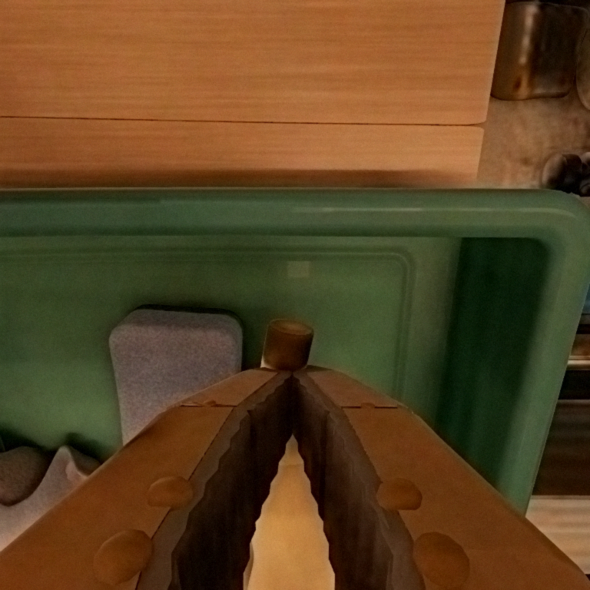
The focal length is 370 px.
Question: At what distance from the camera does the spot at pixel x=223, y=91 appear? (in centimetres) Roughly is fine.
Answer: 18

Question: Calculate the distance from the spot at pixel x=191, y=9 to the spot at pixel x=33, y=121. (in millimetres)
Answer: 92

